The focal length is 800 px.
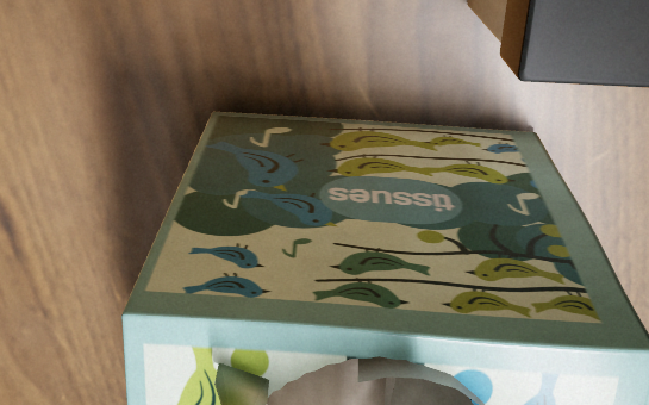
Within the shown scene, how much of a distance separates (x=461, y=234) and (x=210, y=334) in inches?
2.87

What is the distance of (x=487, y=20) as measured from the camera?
0.23 meters

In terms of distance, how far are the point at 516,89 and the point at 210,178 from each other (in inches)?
4.47

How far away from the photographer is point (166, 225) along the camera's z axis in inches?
7.62

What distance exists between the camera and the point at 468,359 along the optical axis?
162 mm

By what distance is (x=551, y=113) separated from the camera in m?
0.28

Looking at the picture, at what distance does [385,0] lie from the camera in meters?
0.26

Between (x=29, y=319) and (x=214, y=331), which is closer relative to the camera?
(x=214, y=331)

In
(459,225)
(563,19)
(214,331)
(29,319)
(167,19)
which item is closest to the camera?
(214,331)

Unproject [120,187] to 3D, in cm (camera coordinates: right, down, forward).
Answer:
(-7.3, -0.5, 28.6)

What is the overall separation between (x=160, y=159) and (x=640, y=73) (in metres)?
0.16

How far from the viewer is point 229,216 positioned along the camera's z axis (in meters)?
0.20

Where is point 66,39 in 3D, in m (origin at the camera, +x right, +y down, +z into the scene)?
(-0.085, -0.054, 0.263)

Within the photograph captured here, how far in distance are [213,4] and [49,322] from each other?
5.56 inches

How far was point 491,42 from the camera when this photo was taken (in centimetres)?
26.4

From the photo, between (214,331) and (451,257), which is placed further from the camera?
(451,257)

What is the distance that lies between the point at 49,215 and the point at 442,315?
177 millimetres

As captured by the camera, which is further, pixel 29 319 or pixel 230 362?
pixel 29 319

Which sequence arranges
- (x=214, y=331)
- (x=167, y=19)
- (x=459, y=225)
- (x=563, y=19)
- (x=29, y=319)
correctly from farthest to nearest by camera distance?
(x=29, y=319)
(x=167, y=19)
(x=459, y=225)
(x=563, y=19)
(x=214, y=331)

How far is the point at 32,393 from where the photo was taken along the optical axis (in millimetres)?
324

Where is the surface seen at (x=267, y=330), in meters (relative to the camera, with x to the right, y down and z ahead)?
(-0.011, 0.026, 0.159)

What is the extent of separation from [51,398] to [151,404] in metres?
0.18

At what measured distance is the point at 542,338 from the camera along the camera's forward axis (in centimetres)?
16.1
